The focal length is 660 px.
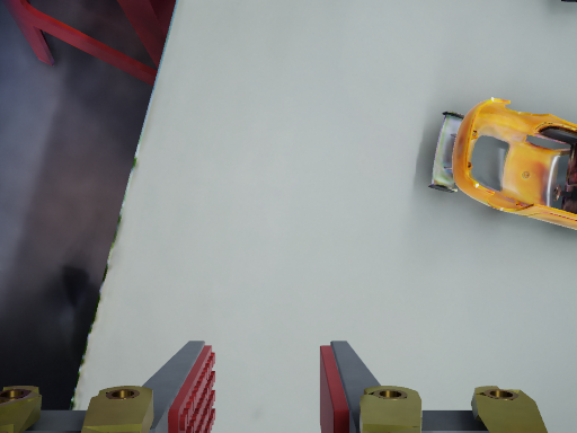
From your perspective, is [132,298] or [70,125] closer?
[132,298]

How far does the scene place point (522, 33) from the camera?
39.2 cm

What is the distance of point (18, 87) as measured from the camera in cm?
111.9

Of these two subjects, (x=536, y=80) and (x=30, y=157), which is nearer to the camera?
(x=536, y=80)

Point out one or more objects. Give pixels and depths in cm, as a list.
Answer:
- orange toy car shell (496, 148): 36.6 cm
- red stool (26, 20): 97.0 cm

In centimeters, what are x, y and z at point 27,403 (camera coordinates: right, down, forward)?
(-4.5, 3.2, 11.5)

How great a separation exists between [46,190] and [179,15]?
774 mm

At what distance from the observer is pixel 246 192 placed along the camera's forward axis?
0.379 m

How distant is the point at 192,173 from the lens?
38.1 cm

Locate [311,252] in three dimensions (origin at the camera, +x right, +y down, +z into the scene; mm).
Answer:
(13, 20, 373)

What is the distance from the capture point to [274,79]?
389 mm

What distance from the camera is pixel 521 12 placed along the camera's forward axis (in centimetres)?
39.4

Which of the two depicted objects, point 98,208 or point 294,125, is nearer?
point 294,125

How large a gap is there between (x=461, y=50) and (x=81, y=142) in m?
0.840

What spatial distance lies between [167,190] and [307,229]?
0.083 metres

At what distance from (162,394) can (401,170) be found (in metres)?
0.269

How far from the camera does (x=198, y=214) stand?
0.377 metres

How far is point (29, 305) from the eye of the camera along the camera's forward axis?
1.061 meters
